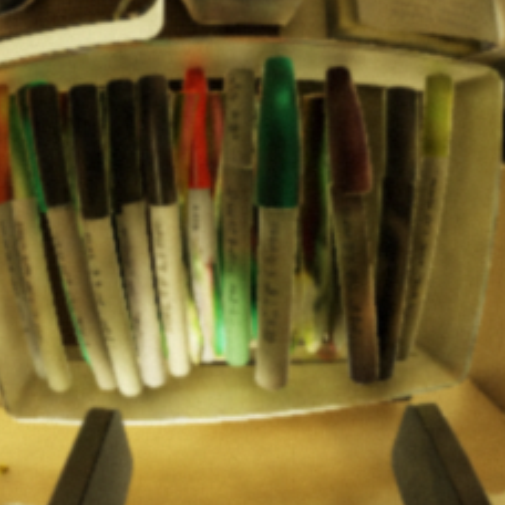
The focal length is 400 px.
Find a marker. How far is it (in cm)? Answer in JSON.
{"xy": [359, 300], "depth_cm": 16.1}
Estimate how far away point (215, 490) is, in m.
0.166
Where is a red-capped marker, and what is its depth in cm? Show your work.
Position in the image: (196, 189)
Opposite edges: (197, 66), (203, 259)
Span in pixels = √((203 − 197)² + (259 − 66)²) = 193 px
True span ≈ 8.2 cm
Depth = focal length × true span / span in pixels = 400 × 8.2 / 193 = 17.0 cm
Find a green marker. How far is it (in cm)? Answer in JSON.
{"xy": [277, 235], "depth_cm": 15.0}
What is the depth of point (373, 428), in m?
0.206
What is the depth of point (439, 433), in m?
0.069
